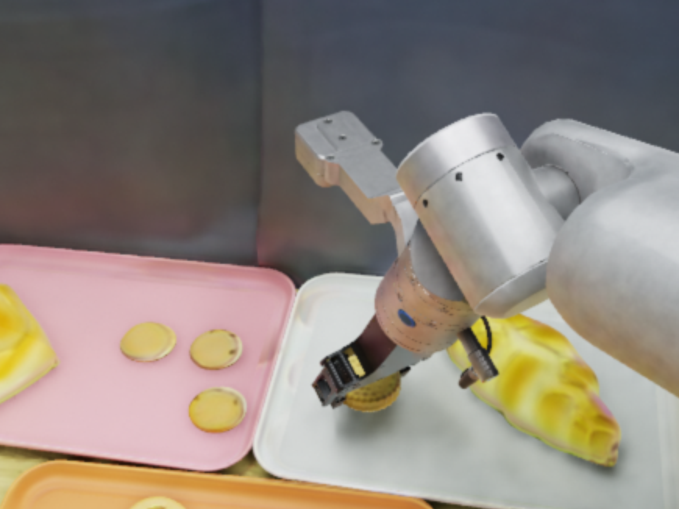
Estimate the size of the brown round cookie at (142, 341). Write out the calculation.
True span: about 4.6 cm
Endpoints: (120, 341), (176, 341)
Apparent span = 176 - 120 = 56 px
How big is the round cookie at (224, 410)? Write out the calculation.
True span: about 4.3 cm
Endpoints: (189, 410), (246, 410)
Apparent span = 246 - 189 = 57 px
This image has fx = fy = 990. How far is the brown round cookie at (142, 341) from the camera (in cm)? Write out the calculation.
Distance = focal length * true span / apparent span = 990 * 4.6 / 56 = 81.3 cm
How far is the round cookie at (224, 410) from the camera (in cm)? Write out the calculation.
Distance = focal length * true span / apparent span = 990 * 4.3 / 57 = 74.7 cm
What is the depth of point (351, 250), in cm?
82.5
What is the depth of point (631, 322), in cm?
37.3
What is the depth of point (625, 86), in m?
0.67
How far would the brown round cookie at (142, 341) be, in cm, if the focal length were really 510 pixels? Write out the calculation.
Distance = focal length * true span / apparent span = 510 * 4.6 / 56 = 41.9 cm
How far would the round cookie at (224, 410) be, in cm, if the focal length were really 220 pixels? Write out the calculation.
Distance = focal length * true span / apparent span = 220 * 4.3 / 57 = 16.6 cm
